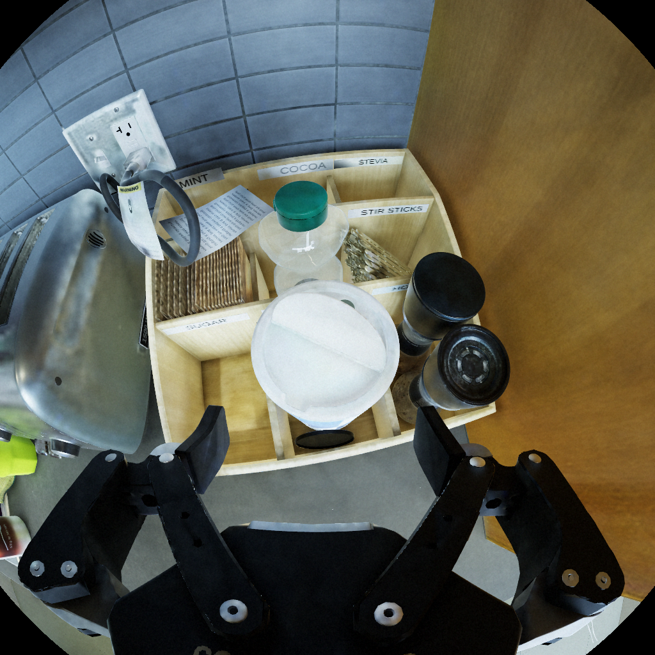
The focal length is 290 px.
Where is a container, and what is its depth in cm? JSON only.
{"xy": [315, 240], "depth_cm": 20.5}
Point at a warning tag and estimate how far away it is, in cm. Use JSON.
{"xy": [130, 187], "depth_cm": 16.3}
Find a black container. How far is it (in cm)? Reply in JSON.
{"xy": [453, 372], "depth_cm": 17.9}
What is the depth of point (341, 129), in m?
0.278
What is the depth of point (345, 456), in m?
0.216
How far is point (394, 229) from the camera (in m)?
0.295
